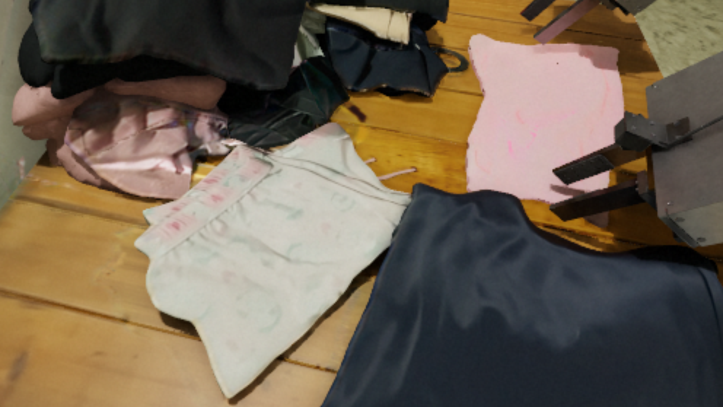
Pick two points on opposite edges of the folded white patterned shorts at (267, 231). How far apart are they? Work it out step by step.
True size ~ 26.1 cm
Endpoints: (175, 317), (355, 150)
Size in the image = sqrt((355 - 175)**2 + (317 - 150)**2) = 246 px
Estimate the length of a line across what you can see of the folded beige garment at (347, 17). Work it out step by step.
True size ~ 12.8 cm
Endpoints: (313, 11), (409, 28)
Size in the image = sqrt((409 - 313)**2 + (28 - 11)**2) = 97 px
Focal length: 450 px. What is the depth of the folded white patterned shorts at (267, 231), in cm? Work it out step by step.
Distance = focal length * true size / size in the image = 450 * 26.1 / 246 = 47.7 cm
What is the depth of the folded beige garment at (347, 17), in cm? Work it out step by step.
Distance = focal length * true size / size in the image = 450 * 12.8 / 97 = 59.4 cm
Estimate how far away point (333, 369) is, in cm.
38.9
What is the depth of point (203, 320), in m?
0.382
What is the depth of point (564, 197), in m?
0.505
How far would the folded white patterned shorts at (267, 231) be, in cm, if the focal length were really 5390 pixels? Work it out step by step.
Distance = focal length * true size / size in the image = 5390 * 26.1 / 246 = 571.9 cm
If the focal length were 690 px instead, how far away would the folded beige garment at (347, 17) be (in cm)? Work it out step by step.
Distance = focal length * true size / size in the image = 690 * 12.8 / 97 = 91.1 cm
